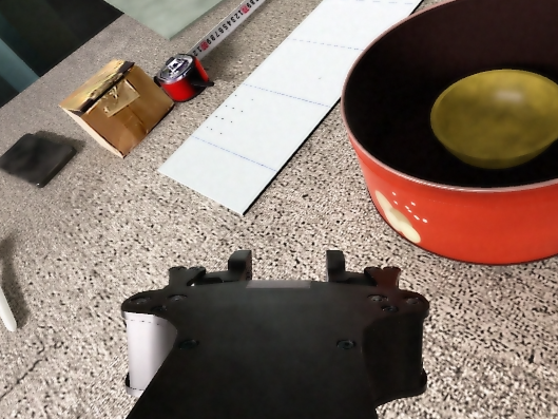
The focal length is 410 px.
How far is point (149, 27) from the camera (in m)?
0.769
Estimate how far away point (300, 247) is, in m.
0.361
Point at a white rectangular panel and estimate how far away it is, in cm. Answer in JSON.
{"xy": [274, 124], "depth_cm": 46.9}
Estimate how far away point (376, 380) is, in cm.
10.8
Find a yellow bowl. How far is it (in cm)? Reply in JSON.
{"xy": [508, 115], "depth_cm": 36.5}
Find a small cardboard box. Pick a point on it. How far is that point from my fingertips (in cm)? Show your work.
Where the fingertips would meet: at (288, 270), depth ≈ 18.7 cm
Small cardboard box: at (122, 108), depth ≈ 52.0 cm
Ahead = object depth - fingertip depth = 52.0 - 18.7 = 33.3 cm
Right of the fingertips ≈ -22.9 cm
Down from the fingertips ≈ -14.6 cm
Total distance = sqrt(ahead^2 + right^2 + down^2) = sqrt(33.3^2 + (-22.9)^2 + (-14.6)^2) = 43.0 cm
